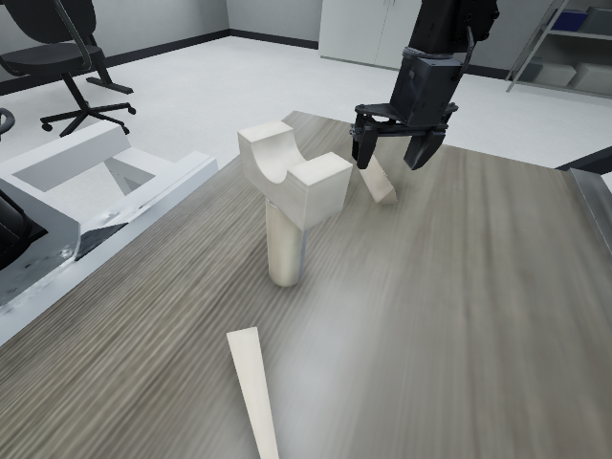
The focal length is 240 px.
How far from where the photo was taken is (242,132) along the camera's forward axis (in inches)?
5.16

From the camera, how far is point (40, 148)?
12.51 inches

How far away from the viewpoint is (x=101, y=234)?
227mm

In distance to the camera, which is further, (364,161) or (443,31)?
(364,161)

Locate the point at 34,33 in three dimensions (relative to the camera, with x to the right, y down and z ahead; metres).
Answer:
(-1.433, -1.031, 1.153)

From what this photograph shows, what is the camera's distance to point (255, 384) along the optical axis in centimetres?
12.9

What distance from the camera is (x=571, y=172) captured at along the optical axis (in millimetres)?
349

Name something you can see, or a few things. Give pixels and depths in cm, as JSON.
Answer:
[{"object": "wooden triangular wedge", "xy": [378, 182], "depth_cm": 28.9}, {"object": "wooden arch", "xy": [306, 196], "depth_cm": 10.7}]

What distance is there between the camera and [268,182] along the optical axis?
0.129 metres

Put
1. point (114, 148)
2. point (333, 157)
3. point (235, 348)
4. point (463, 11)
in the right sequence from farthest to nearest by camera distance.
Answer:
point (114, 148) → point (463, 11) → point (235, 348) → point (333, 157)

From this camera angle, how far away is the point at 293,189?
4.45 inches

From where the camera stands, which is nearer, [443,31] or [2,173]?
[443,31]

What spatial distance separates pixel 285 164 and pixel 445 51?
171 mm

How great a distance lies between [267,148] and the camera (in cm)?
13.2

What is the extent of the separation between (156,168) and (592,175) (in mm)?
615

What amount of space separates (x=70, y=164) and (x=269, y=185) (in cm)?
39.7

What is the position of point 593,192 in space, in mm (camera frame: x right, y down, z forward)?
(341, -44, 318)
